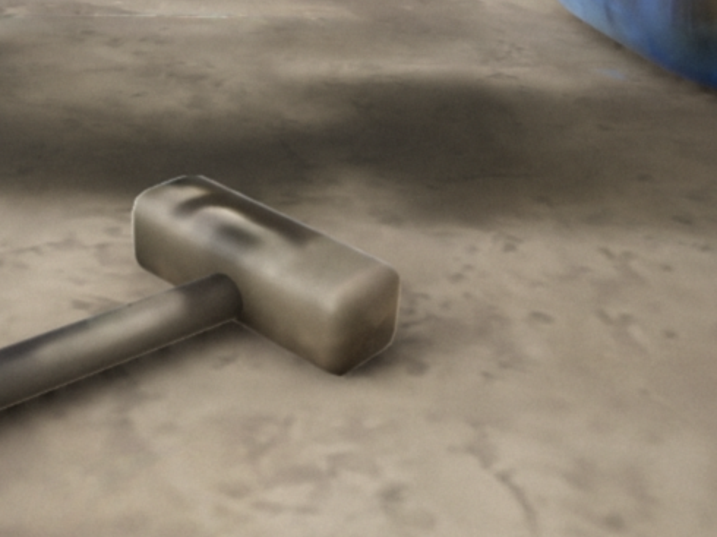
Judging from the image, how far is the hammer at <212, 233> from the spot at pixel <302, 351> (cm)? Answer: The distance from the hammer at <212, 233> to the spot at pixel <302, 351> is 6.2 cm.
Judging from the image, how far is the spot at pixel <19, 394> from the spot at pixel <619, 277> (cm)? Answer: The distance from the spot at pixel <19, 394> to the spot at pixel <619, 277> is 27.4 cm.
Judging from the image, how far is the spot at pixel <420, 283> from the spot at pixel <243, 385> (cm)? Answer: The distance from the spot at pixel <420, 283> to the spot at pixel <243, 385> is 11.1 cm.
